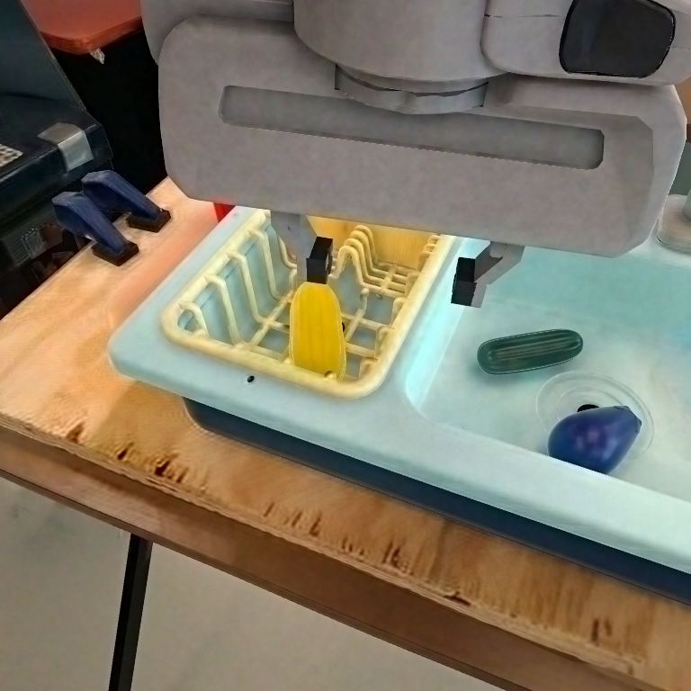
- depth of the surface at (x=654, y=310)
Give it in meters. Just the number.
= 0.379
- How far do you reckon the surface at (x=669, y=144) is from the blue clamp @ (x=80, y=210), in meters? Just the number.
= 0.436
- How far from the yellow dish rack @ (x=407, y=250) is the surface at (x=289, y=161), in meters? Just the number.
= 0.180
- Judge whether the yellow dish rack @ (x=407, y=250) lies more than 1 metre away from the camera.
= No.
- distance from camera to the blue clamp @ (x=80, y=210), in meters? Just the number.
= 0.486
